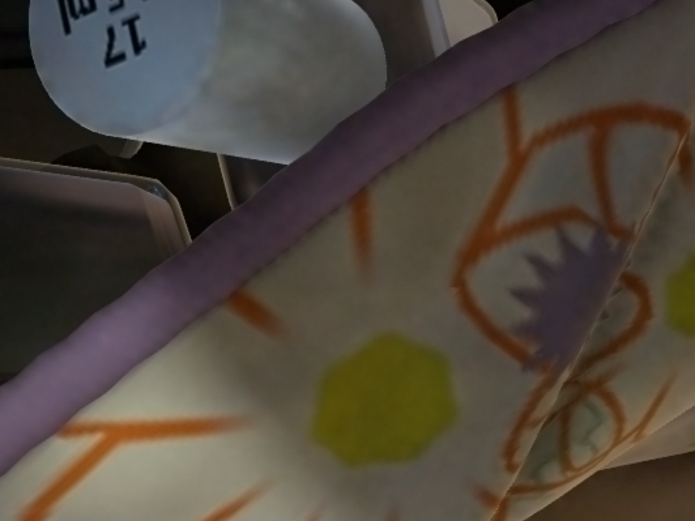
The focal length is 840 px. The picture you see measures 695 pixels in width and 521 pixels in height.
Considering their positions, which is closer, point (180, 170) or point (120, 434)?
point (120, 434)

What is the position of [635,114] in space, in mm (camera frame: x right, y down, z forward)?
(22, -11, 62)

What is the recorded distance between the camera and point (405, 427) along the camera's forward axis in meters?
0.067

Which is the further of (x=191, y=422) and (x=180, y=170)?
(x=180, y=170)

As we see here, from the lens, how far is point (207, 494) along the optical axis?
6.1 cm

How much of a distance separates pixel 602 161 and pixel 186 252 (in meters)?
0.032

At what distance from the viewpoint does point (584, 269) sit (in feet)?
0.212

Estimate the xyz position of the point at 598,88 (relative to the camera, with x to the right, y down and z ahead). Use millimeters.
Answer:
(19, -13, 62)

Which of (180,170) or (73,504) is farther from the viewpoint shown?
(180,170)

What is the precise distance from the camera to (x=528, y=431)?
0.070 m

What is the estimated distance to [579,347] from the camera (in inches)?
2.70

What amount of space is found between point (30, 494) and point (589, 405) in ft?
0.162

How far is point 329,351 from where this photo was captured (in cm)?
6.1

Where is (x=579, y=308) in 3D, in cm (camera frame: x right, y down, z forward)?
(1.8, 0.4, 6.6)

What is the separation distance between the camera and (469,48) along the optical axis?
2.26 inches

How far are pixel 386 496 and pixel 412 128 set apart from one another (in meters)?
0.032

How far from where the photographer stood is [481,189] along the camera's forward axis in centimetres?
6.1

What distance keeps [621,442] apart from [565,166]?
3.5 centimetres

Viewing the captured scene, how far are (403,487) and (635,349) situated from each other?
25 millimetres

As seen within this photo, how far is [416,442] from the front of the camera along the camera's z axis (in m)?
0.068

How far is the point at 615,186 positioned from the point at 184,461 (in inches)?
1.48
